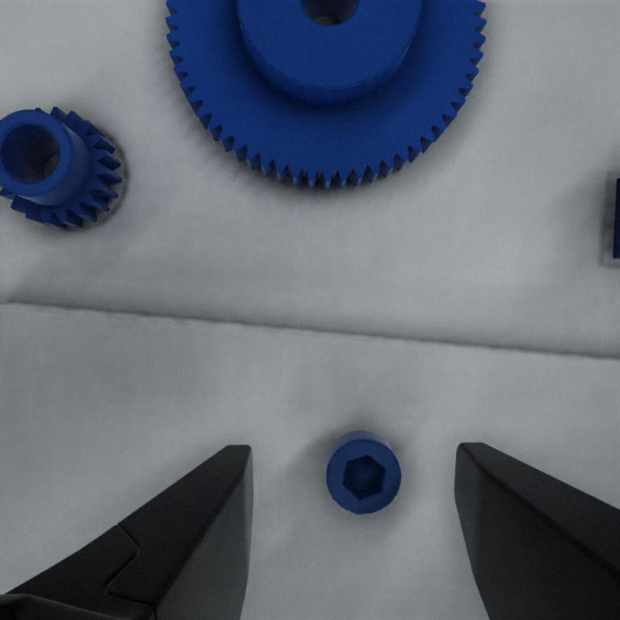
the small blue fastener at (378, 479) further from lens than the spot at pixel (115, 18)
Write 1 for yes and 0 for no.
0
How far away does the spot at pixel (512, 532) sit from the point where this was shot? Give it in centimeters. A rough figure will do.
9
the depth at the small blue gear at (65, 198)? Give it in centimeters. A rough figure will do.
13
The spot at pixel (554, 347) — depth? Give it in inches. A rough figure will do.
6
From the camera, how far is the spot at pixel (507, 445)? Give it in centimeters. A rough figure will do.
13
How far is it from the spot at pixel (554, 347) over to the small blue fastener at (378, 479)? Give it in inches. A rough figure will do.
2
